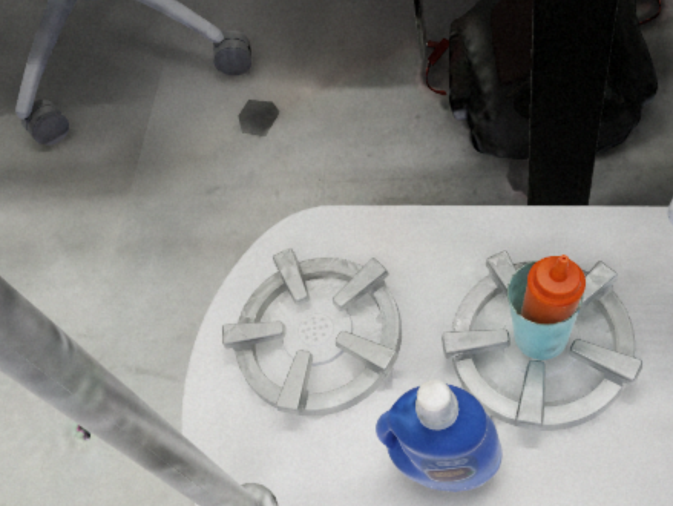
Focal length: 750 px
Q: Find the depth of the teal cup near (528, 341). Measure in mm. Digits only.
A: 501
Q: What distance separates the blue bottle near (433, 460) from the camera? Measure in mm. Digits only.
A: 444
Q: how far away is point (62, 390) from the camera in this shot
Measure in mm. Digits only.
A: 287
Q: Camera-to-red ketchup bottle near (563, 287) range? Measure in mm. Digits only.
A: 448
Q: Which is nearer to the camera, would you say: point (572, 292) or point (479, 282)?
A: point (572, 292)
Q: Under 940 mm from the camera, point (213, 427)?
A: Yes.
